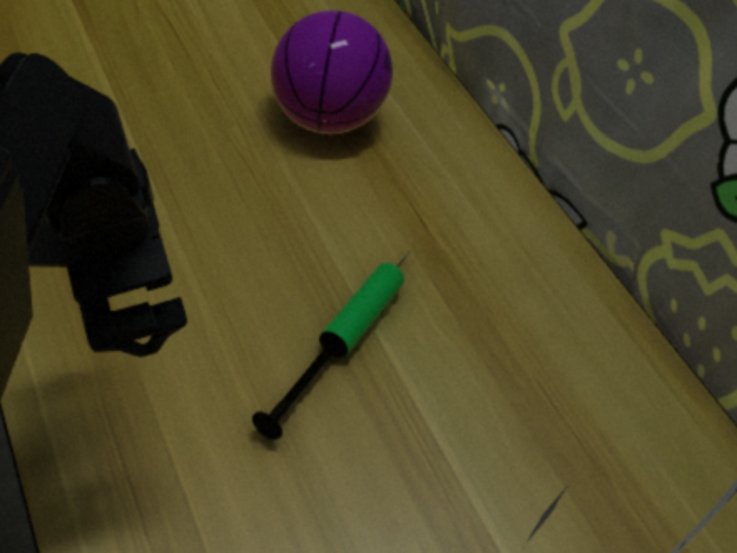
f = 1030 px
Input: Camera distance of the purple mini basketball at (x=320, y=89) in inches?
Output: Around 41.5 inches.
Input: Work out how far pixel (x=488, y=139) is from the camera's viewpoint. Report lengths in inches.
Output: Around 46.6 inches.
Input: Give me the depth of the green hand pump at (x=358, y=313). Report lengths in inches.
Output: Around 36.8 inches.
Input: Estimate how far pixel (x=361, y=42) lies from the green hand pump at (x=358, y=313) in the physical scene. Report lengths in inches.
Output: Around 11.8 inches.
Input: What is the depth value of pixel (x=376, y=102) in inches?
Output: Around 42.9 inches.
Input: For this image, is the camera closer to pixel (x=361, y=42) or not, when compared with pixel (x=366, y=487)?
Output: No.
Input: Figure out the depth difference between pixel (x=126, y=124) and the closer pixel (x=472, y=530)
Report lengths in inches.
Output: Around 10.2 inches.
